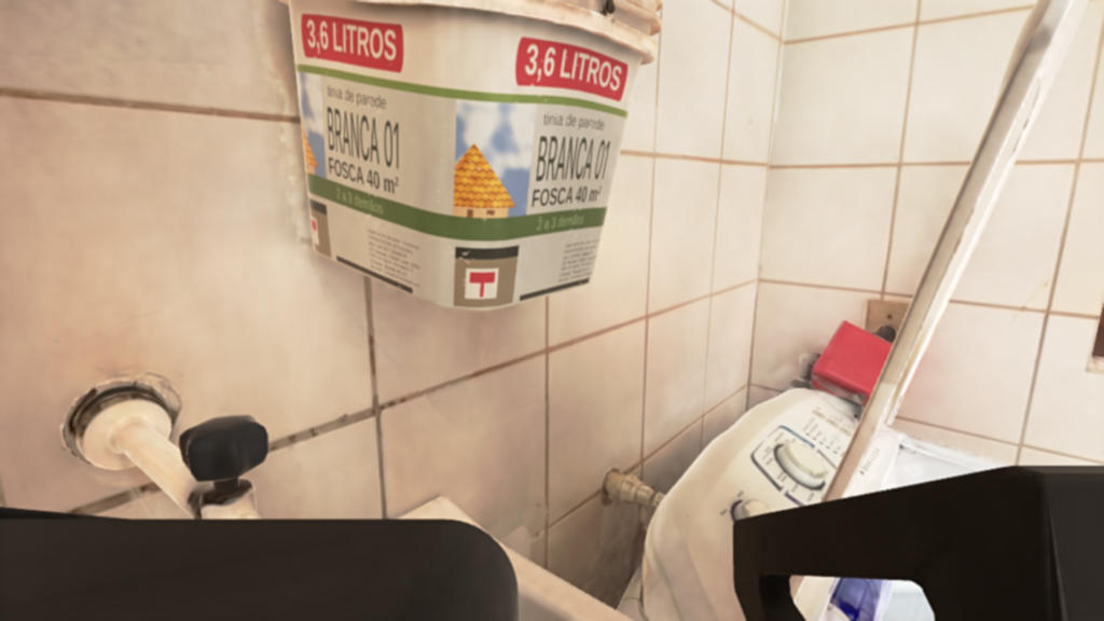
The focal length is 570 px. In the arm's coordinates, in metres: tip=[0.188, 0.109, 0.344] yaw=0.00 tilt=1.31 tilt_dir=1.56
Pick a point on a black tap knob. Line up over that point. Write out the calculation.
Black tap knob: at (212, 456)
Spot straight below the gripper: below the picture
Offset right in the picture ≈ -0.117 m
Offset up in the picture ≈ 0.087 m
Picture right, in the arm's axes = (cos(yaw), sin(yaw)) = (cos(0.00), sin(0.00)) = (1.000, 0.000)
Picture up, in the arm's axes = (-sin(yaw), cos(yaw)) = (0.000, 1.000)
Move = offset right * picture right + offset up * picture up = -0.117 * (1.000, 0.000) + 0.087 * (0.000, 1.000) = (-0.117, 0.087) m
Goal = tip + move = (0.188, 0.109) + (-0.117, 0.087) = (0.071, 0.196) m
Distance to move = sqrt((-0.117)^2 + 0.087^2) = 0.146 m
Lined up already (within 0.02 m)? 0.146 >= 0.02, so no
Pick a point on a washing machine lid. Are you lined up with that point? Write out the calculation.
Washing machine lid: at (973, 196)
Spot straight below the gripper: below the picture
Offset right in the picture ≈ 0.238 m
Offset up in the picture ≈ 0.211 m
Picture right, in the arm's axes = (cos(yaw), sin(yaw)) = (cos(0.00), sin(0.00)) = (1.000, 0.000)
Picture up, in the arm's axes = (-sin(yaw), cos(yaw)) = (0.000, 1.000)
Move = offset right * picture right + offset up * picture up = 0.238 * (1.000, 0.000) + 0.211 * (0.000, 1.000) = (0.238, 0.211) m
Goal = tip + move = (0.188, 0.109) + (0.238, 0.211) = (0.426, 0.320) m
Distance to move = sqrt(0.238^2 + 0.211^2) = 0.318 m
Lined up (within 0.02 m)? 0.318 >= 0.02, so no
